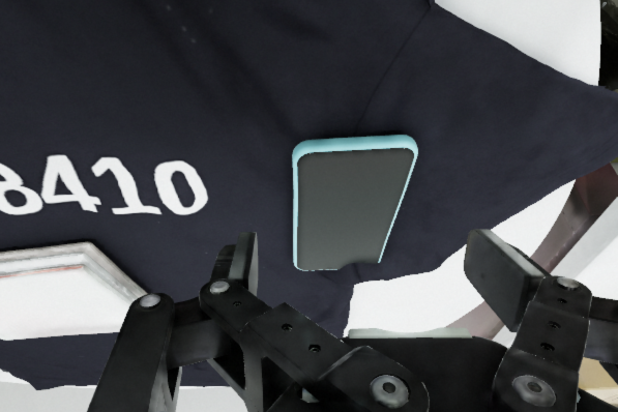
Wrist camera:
1. L/R offset to the spot at (x=213, y=71) from the tips? Reply in plain English.
It comes to 65 mm left.
2. Q: lateral offset of the spot at (x=330, y=203) from the end effector's fingertips. Reply in plain English.
Approximately 2 mm left.
3. Estimate how much forward motion is left before the fingertips draw level with the spot at (x=213, y=71). Reply in plain English.
About 39 mm, forward only.
